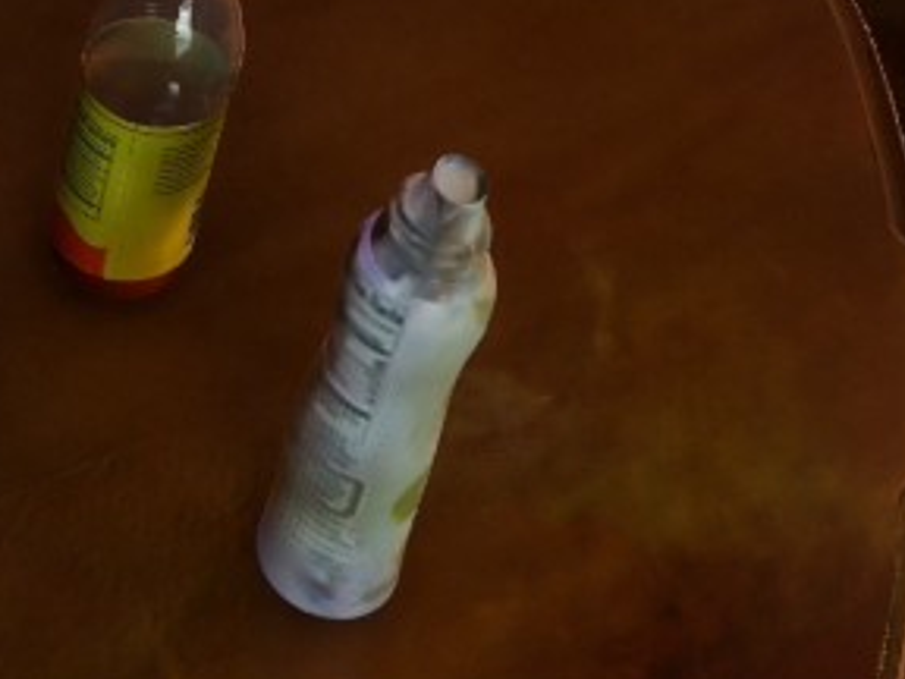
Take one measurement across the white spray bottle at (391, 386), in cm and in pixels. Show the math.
Actual size ≈ 4.9 cm
Edge pixels: (314, 359), (445, 405)
Apparent size = √((445 − 314)² + (405 − 359)²) = 139 px
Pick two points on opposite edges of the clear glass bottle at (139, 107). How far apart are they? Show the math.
Actual size ≈ 5.6 cm
Edge pixels: (72, 91), (222, 127)
Apparent size = √((222 − 72)² + (127 − 91)²) = 154 px
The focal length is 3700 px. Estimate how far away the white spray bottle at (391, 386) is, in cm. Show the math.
Distance from the camera = focal length × actual size / apparent size = 3700 × 4.9 / 139 = 130.4 cm
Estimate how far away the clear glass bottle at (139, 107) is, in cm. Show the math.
Distance from the camera = focal length × actual size / apparent size = 3700 × 5.6 / 154 = 134.5 cm
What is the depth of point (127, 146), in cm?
133.3
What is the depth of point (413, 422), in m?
1.25
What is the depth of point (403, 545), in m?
1.31
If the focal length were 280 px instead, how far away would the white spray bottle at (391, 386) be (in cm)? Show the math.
Distance from the camera = focal length × actual size / apparent size = 280 × 4.9 / 139 = 9.9 cm
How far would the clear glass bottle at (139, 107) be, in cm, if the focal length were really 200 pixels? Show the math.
Distance from the camera = focal length × actual size / apparent size = 200 × 5.6 / 154 = 7.3 cm
